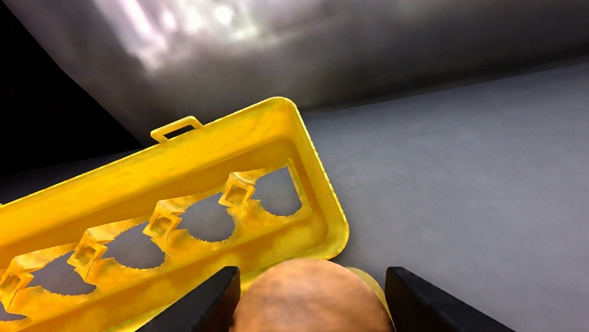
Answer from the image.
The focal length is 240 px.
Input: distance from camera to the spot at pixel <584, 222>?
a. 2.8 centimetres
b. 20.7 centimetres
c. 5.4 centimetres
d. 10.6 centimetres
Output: d. 10.6 centimetres
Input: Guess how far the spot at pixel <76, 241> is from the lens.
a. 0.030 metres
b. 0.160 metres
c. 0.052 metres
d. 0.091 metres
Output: b. 0.160 metres
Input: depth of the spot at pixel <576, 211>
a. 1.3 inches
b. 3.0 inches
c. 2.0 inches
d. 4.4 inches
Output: d. 4.4 inches
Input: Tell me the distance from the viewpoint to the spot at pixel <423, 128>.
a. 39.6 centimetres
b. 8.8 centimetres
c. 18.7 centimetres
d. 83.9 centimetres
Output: c. 18.7 centimetres
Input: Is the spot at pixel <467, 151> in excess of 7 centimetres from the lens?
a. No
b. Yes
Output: b. Yes
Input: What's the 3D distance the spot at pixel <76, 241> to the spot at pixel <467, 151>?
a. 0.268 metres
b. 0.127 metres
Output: a. 0.268 metres
